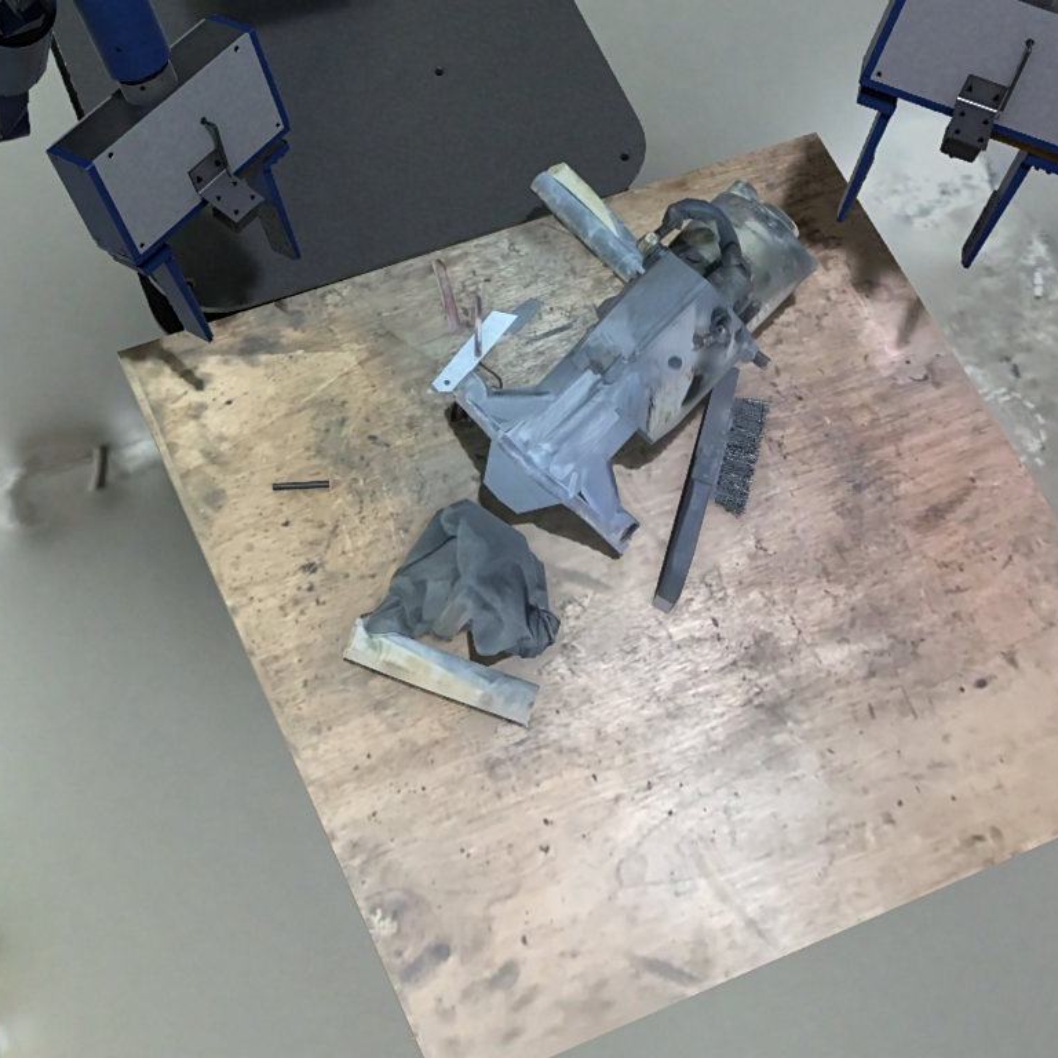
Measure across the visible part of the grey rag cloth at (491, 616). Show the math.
Real span ≈ 12.9 cm
Endpoints: (407, 555), (541, 652)
Apparent span = √((541 - 407)² + (652 - 555)²) = 165 px
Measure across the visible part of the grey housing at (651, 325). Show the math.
Real span ≈ 31.1 cm
Endpoints: (509, 506), (757, 191)
Apparent span = √((757 - 509)² + (506 - 191)²) = 401 px
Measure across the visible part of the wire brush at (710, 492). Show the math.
Real span ≈ 5.3 cm
Endpoints: (683, 485), (746, 502)
Apparent span = √((746 - 683)² + (502 - 485)²) = 65 px
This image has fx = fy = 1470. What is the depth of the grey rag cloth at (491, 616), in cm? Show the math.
Distance = focal length × real span / apparent span = 1470 × 12.9 / 165 = 114.9 cm
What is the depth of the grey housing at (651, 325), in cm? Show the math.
Distance = focal length × real span / apparent span = 1470 × 31.1 / 401 = 114.0 cm
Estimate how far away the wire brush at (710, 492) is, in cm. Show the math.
Distance = focal length × real span / apparent span = 1470 × 5.3 / 65 = 119.9 cm
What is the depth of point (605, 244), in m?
1.259
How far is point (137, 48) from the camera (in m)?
0.906
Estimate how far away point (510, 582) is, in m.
1.123
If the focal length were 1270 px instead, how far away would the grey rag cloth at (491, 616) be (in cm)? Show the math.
Distance = focal length × real span / apparent span = 1270 × 12.9 / 165 = 99.3 cm
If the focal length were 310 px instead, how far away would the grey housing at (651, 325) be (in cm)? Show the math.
Distance = focal length × real span / apparent span = 310 × 31.1 / 401 = 24.0 cm
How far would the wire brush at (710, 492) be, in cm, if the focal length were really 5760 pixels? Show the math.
Distance = focal length × real span / apparent span = 5760 × 5.3 / 65 = 469.7 cm
